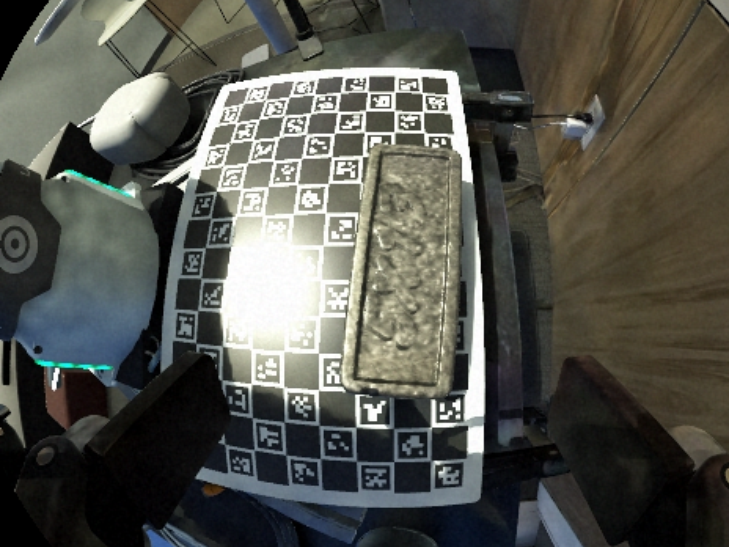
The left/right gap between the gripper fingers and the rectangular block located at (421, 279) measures 0.014 m right.
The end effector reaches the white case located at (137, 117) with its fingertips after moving 0.287 m left, 0.153 m up and 0.190 m forward.
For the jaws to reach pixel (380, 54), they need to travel 0.019 m left, 0.206 m up and 0.271 m forward.
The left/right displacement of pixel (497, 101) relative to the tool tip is 0.076 m right.
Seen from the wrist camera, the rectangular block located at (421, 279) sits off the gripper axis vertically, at 0.004 m up.
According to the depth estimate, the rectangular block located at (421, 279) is 0.139 m from the camera.
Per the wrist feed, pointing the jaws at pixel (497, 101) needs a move up.
